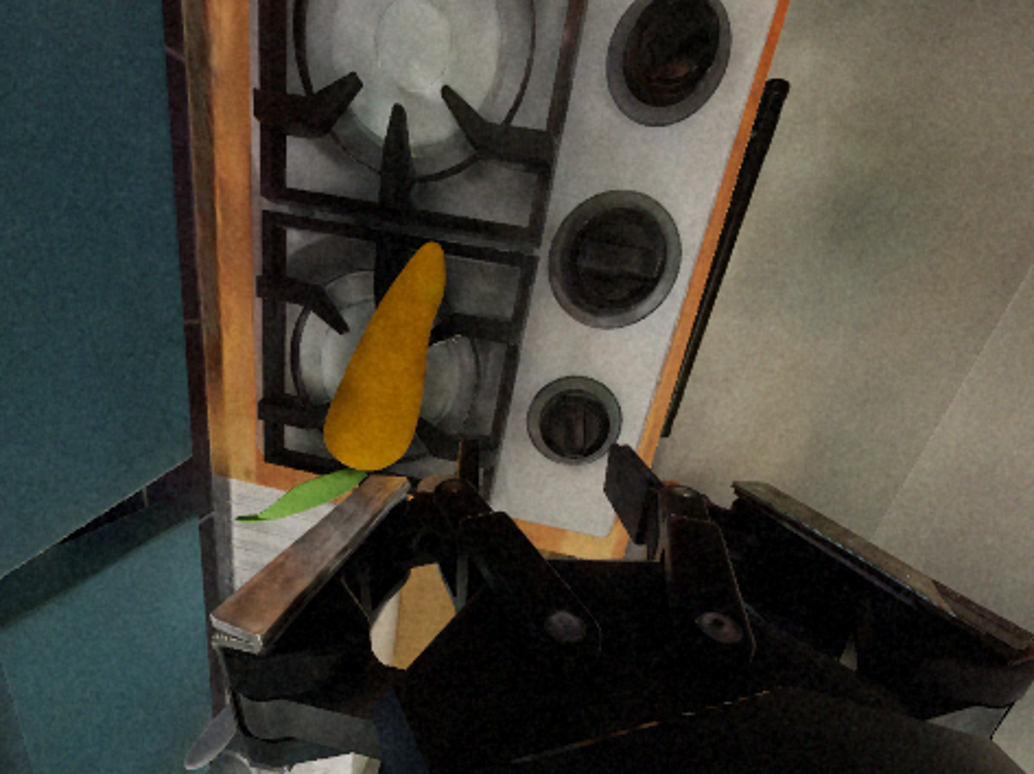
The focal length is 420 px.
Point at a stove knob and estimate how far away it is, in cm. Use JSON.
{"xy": [560, 416], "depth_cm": 21.4}
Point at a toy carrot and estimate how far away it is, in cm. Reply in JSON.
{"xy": [372, 394], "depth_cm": 18.3}
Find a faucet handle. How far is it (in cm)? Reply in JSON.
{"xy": [224, 722], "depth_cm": 24.2}
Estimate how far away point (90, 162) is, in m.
0.148
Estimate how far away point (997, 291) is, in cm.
65.7
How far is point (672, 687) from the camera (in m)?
0.066
